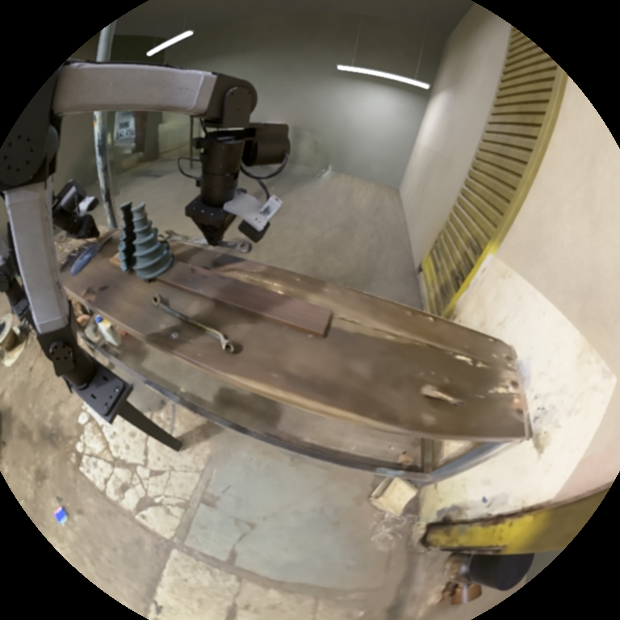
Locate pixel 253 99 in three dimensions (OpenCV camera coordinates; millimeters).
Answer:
(-71, -263, 214)

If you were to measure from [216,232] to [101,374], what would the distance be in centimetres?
32.8

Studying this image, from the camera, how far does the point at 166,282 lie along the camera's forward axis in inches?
19.04

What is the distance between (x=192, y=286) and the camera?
479 millimetres

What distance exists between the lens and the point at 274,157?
0.997 feet

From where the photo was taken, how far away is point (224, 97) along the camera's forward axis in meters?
0.190

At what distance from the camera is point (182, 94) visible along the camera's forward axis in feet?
0.524

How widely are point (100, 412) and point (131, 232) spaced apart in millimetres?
440

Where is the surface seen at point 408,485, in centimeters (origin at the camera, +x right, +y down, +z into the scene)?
(33.8, 60.4, 62.6)

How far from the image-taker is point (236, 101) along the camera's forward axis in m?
0.199

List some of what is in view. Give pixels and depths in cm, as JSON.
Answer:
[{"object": "small cream block", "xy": [390, 500], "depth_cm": 58.9}, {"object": "white bottle", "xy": [106, 330], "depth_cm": 81.4}]

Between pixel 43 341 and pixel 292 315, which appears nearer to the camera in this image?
pixel 43 341

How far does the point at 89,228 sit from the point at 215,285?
1.482 ft

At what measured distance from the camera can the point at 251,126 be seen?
24.7 cm

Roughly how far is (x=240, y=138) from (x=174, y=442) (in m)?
0.847

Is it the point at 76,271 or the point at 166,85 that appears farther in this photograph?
the point at 76,271

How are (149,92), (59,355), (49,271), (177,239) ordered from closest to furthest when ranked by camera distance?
(149,92), (49,271), (59,355), (177,239)

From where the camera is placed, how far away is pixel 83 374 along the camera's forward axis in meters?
0.263
